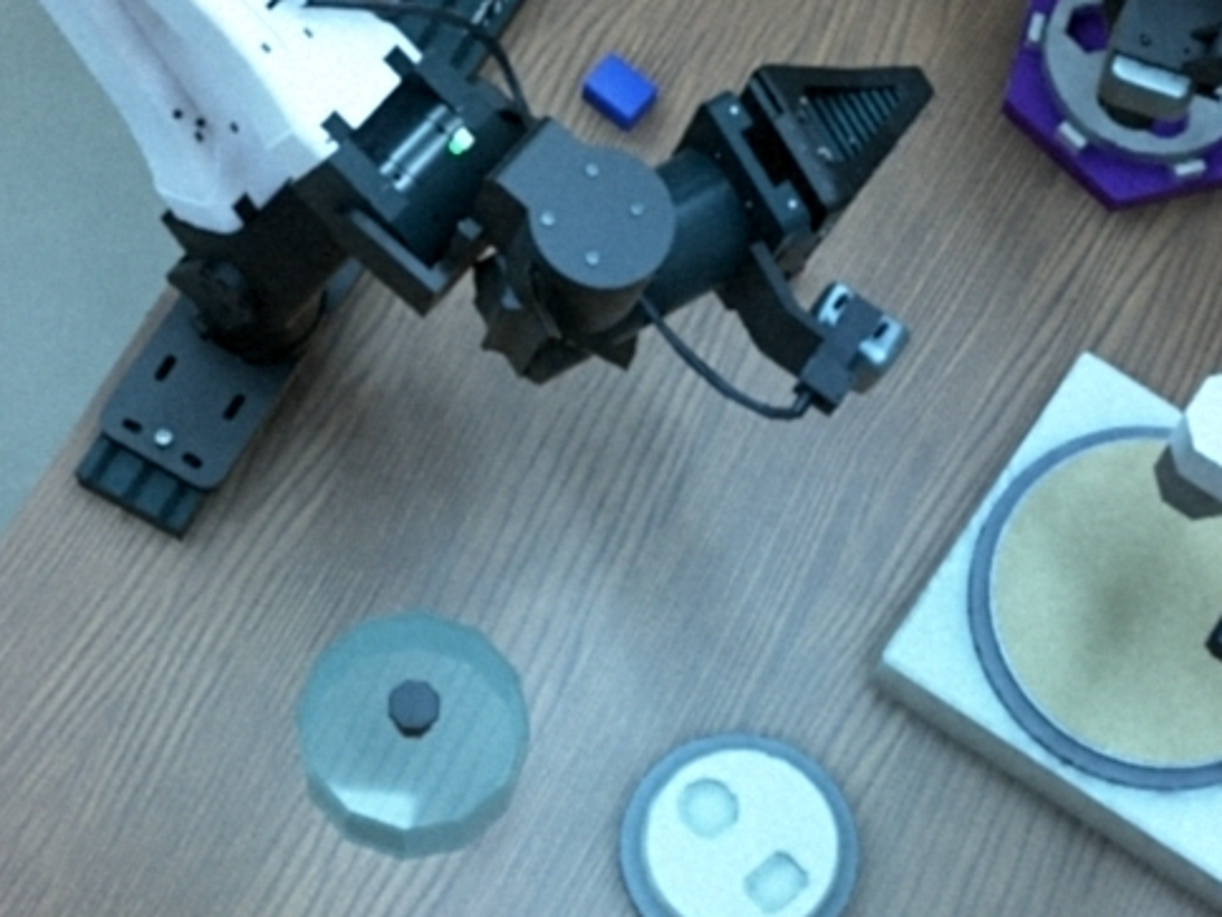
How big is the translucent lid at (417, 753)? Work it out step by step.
True size ≈ 11.8 cm
Opposite edges: (392, 614), (435, 853)
Size in pixels = √((435 - 392)² + (853 - 614)²) = 243 px
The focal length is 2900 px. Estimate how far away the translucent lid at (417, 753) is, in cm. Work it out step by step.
Distance = focal length · true size / size in pixels = 2900 · 11.8 / 243 = 140.8 cm
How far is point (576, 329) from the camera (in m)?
1.153
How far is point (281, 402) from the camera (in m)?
1.482
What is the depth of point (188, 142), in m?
1.286
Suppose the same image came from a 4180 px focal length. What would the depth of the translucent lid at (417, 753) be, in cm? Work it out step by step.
Distance = focal length · true size / size in pixels = 4180 · 11.8 / 243 = 203.0 cm
